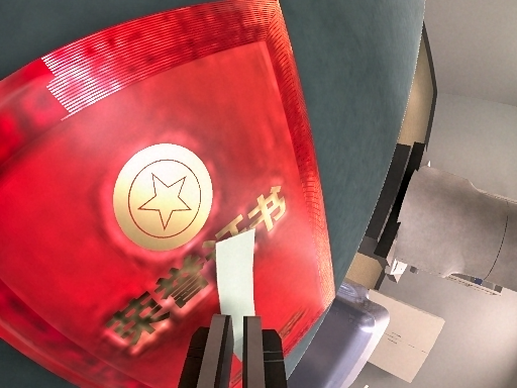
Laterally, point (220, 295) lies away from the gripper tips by 8 millimeters to the left.
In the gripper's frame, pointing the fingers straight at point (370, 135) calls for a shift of 97 millimeters to the right and 63 millimeters up.
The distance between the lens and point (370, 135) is 186 millimeters.
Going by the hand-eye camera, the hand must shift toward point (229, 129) up.
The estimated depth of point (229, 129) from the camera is 84 millimeters.
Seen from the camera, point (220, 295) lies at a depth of 100 millimeters.
